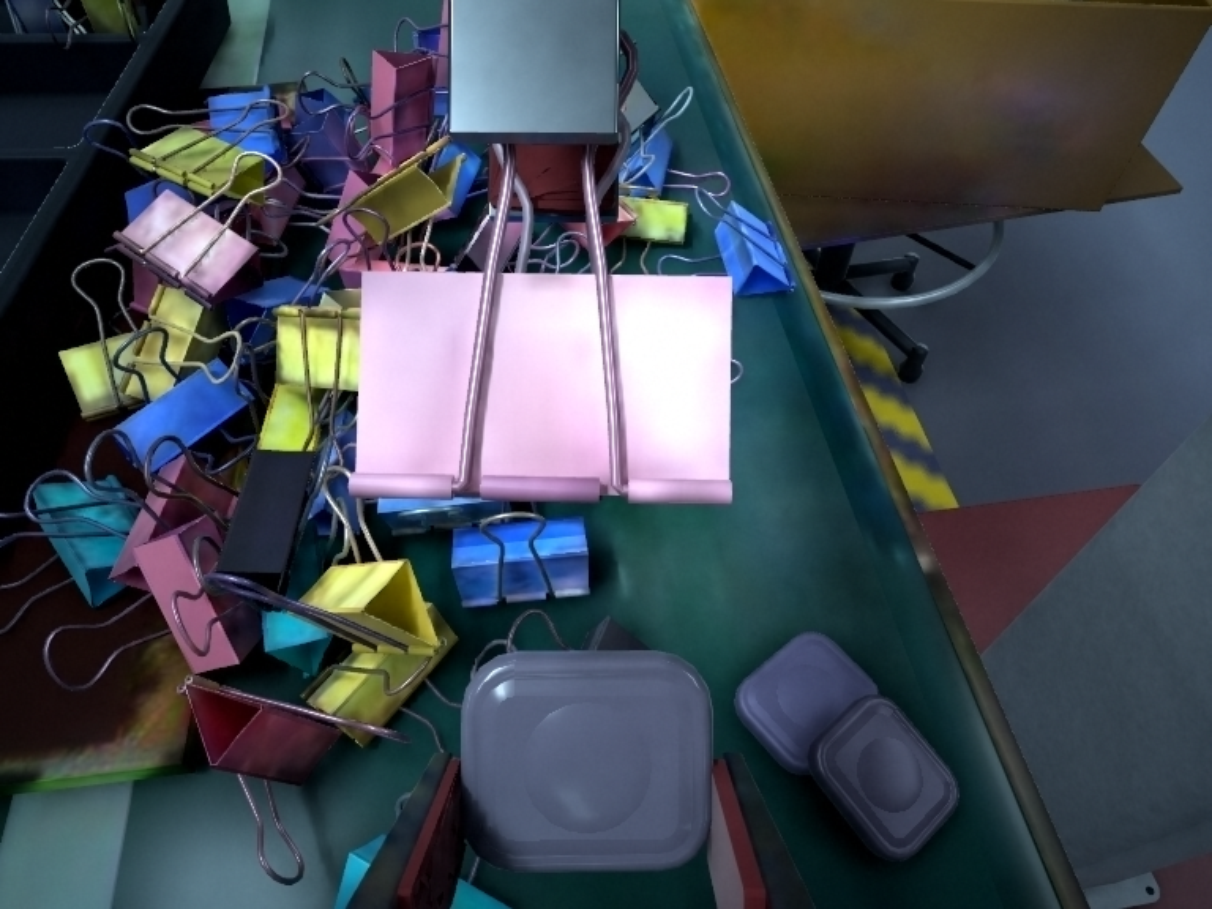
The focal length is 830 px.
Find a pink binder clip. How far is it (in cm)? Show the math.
Pixel: (564, 379)
Edges: (361, 302), (732, 309)
Size in the image = sqrt((732 - 361)**2 + (309 - 302)**2) = 371 px
True size ~ 5.2 cm
Depth = focal length * true size / size in the image = 830 * 5.2 / 371 = 11.6 cm
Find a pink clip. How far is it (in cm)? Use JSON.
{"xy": [234, 633], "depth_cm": 30.4}
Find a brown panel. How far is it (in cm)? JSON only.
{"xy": [811, 232], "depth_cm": 97.6}
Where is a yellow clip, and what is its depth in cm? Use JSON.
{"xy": [390, 598], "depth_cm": 28.3}
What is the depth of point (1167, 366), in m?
1.421
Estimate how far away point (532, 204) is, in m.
0.141
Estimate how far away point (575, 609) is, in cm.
33.9
